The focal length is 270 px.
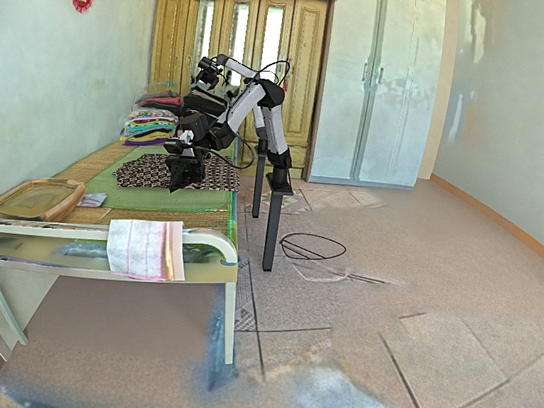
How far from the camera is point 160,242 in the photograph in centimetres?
52.6

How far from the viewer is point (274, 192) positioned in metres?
1.02

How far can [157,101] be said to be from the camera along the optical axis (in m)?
1.89

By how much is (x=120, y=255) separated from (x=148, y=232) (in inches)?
3.19

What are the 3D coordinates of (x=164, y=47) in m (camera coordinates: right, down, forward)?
(-0.928, -1.356, 1.946)

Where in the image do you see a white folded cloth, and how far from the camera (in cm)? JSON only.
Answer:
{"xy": [159, 253], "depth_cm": 52.0}

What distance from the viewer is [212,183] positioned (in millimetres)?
1048

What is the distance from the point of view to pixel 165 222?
1.794 ft

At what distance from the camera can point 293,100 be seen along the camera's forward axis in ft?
7.59

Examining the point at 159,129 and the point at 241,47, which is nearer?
the point at 159,129

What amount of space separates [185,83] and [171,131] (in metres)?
0.79

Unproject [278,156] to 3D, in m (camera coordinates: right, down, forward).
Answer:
(0.023, -0.181, 1.015)

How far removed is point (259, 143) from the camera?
1.58m

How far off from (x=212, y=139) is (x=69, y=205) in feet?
1.64

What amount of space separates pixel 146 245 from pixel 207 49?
208.2 cm

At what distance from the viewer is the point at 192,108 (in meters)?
1.94

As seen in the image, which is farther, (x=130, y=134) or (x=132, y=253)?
(x=130, y=134)

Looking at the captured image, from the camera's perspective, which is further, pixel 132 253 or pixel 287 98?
pixel 287 98
